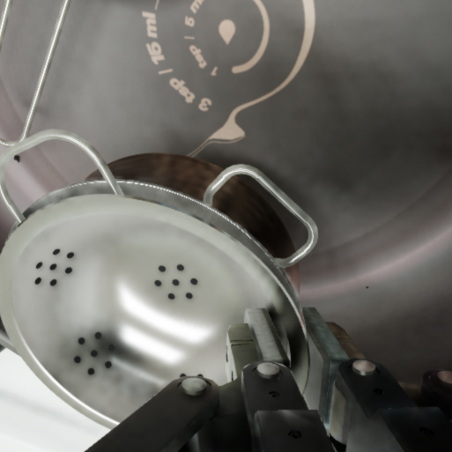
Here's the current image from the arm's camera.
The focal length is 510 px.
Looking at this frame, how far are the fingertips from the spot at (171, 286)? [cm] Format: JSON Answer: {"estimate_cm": 4.1}
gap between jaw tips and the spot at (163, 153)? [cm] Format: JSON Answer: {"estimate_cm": 6.9}
